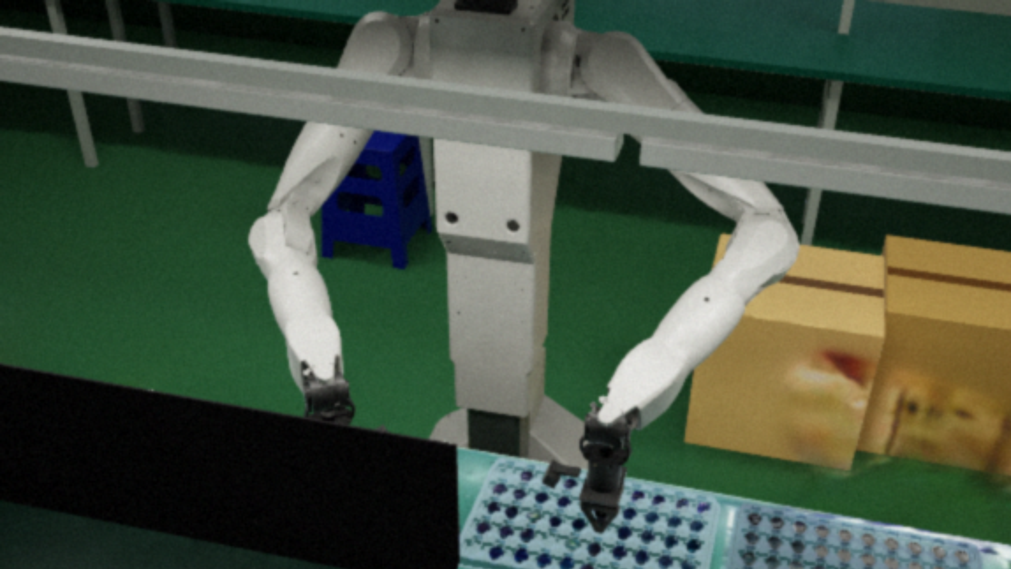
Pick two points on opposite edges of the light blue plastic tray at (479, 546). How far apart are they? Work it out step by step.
Actual size ~ 43.2 cm
Edge pixels: (472, 508), (711, 556)
Apparent size = sqrt((711 - 472)**2 + (556 - 508)**2) = 244 px
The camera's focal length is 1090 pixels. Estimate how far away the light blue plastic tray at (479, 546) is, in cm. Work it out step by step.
Distance from the camera = focal length * actual size / apparent size = 1090 * 43.2 / 244 = 193.0 cm
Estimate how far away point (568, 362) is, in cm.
380.0
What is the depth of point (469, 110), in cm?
154.6
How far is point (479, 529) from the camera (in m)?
1.934
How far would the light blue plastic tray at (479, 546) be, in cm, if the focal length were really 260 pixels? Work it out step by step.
Distance from the camera = focal length * actual size / apparent size = 260 * 43.2 / 244 = 46.0 cm
